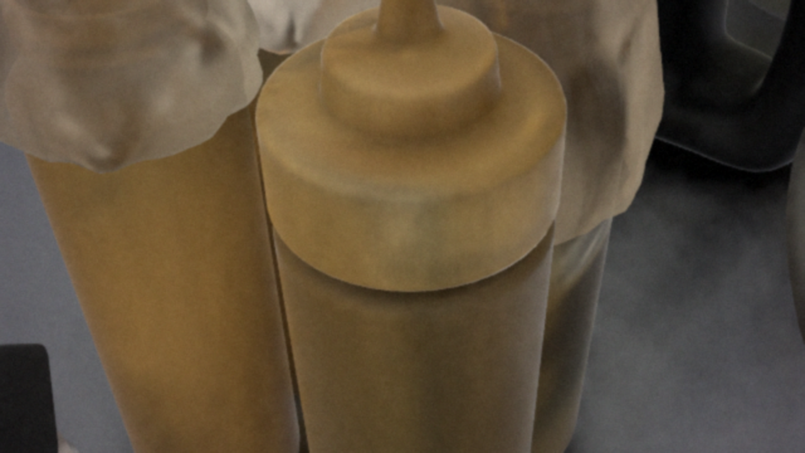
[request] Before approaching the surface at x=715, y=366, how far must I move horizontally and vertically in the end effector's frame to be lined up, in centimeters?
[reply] 11.2 centimeters to the right, 9.8 centimeters down
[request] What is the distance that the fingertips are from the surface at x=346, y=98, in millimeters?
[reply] 67 millimeters
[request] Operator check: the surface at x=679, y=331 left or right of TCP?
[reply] right
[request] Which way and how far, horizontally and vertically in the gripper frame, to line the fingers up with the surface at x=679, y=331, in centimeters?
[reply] 10.3 centimeters to the right, 9.1 centimeters down
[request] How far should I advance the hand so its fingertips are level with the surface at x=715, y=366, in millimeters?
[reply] 227 millimeters
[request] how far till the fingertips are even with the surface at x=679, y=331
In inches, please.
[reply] 9.6 inches
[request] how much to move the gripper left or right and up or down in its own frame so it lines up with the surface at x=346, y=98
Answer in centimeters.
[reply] 1.5 centimeters to the left, 2.4 centimeters up
